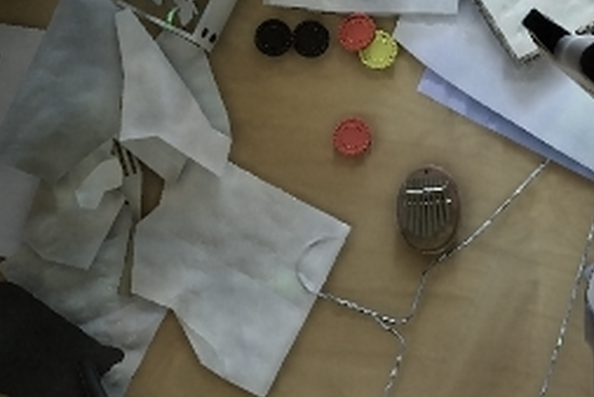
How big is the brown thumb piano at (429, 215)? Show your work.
Actual size ≈ 7.3 cm
Endpoints: (429, 164), (429, 253)
Apparent size = 253 − 164 = 89 px
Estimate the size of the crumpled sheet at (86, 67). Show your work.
Actual size ≈ 15.5 cm
Endpoints: (36, 175), (115, 7)
Apparent size = √((115 − 36)² + (175 − 7)²) = 186 px
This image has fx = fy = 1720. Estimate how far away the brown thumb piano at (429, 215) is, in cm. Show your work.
Depth = focal length × actual size / apparent size = 1720 × 7.3 / 89 = 141.1 cm
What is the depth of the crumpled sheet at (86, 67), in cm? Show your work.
Depth = focal length × actual size / apparent size = 1720 × 15.5 / 186 = 143.3 cm
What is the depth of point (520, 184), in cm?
141.9
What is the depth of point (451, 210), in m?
1.407
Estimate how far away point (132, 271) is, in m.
1.450
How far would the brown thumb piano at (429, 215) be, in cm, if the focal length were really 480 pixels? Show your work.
Depth = focal length × actual size / apparent size = 480 × 7.3 / 89 = 39.4 cm
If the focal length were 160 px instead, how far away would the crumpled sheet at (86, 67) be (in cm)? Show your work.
Depth = focal length × actual size / apparent size = 160 × 15.5 / 186 = 13.3 cm
